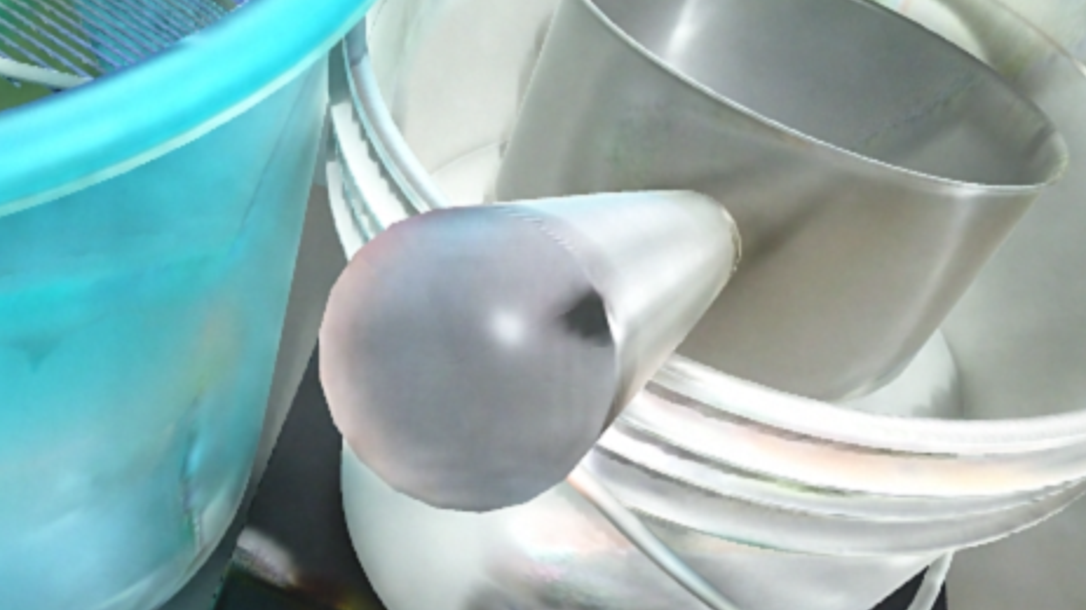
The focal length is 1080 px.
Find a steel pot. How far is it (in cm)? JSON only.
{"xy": [723, 177], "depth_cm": 27.8}
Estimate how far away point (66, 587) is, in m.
0.373
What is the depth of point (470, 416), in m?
0.109
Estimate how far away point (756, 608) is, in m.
0.299
